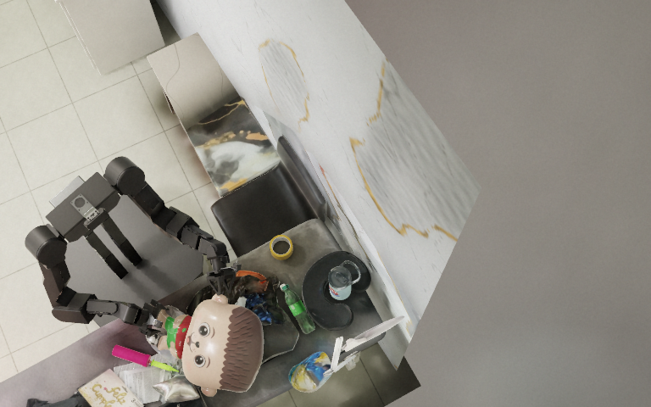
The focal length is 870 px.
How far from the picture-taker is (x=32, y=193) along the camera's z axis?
479.5 centimetres

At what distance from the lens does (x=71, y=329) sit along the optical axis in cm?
454.0

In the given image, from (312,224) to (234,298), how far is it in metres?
0.480

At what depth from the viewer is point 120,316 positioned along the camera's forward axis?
11.227 feet

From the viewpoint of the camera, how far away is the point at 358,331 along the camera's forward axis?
12.034 feet

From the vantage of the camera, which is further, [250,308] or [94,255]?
[94,255]

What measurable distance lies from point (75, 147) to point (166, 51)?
2.957 feet

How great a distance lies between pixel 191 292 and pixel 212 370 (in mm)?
476

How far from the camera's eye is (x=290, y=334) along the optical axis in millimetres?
3590

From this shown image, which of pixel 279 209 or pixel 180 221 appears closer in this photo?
pixel 180 221

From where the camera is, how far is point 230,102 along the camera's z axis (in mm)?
4287

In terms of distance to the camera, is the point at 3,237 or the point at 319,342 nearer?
the point at 319,342

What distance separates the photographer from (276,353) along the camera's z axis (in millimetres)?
3564

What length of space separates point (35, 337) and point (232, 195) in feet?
4.444

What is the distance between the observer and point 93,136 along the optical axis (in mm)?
4910

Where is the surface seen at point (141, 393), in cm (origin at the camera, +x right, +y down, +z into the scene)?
(-75.5, 78.3, 358.7)

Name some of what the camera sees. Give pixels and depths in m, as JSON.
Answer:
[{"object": "printed packet", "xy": [141, 382], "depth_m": 3.598}, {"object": "black neck pillow", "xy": [319, 302], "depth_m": 3.603}, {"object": "silver star balloon", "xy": [182, 385], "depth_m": 3.464}]

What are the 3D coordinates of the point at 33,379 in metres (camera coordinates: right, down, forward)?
(-1.209, 0.728, 3.609)
